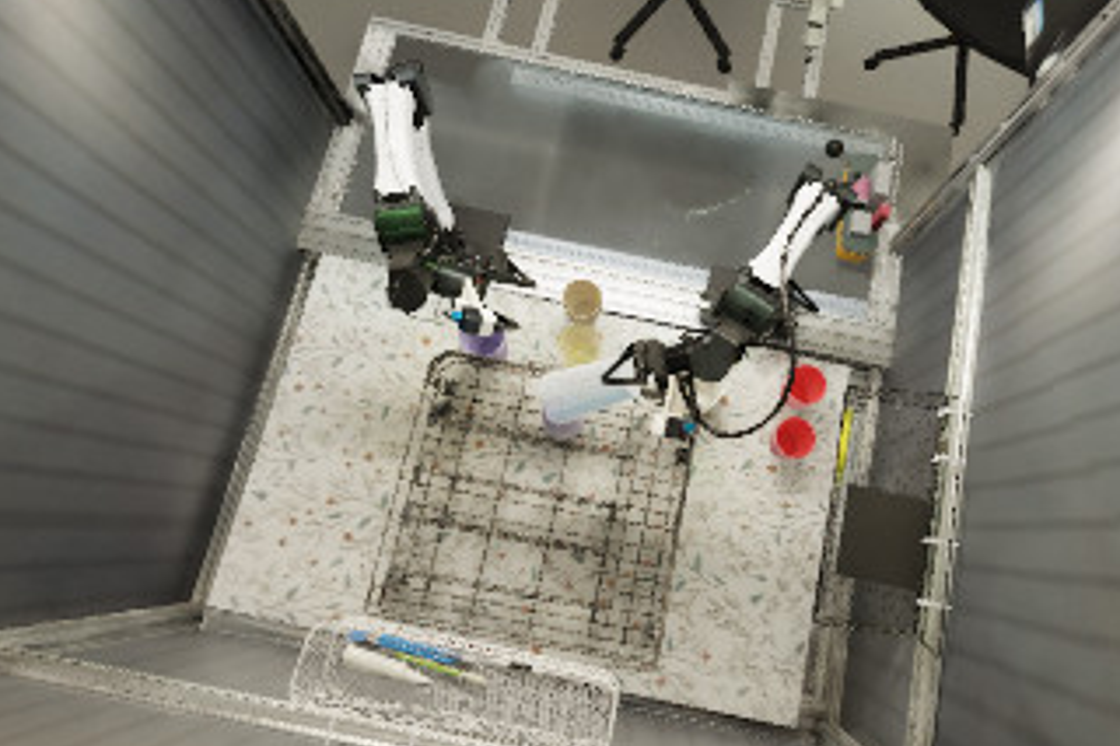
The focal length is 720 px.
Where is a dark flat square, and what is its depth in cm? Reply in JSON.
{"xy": [887, 555], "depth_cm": 112.0}
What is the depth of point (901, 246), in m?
1.521
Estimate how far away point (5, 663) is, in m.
0.863
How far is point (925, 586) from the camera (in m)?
1.043
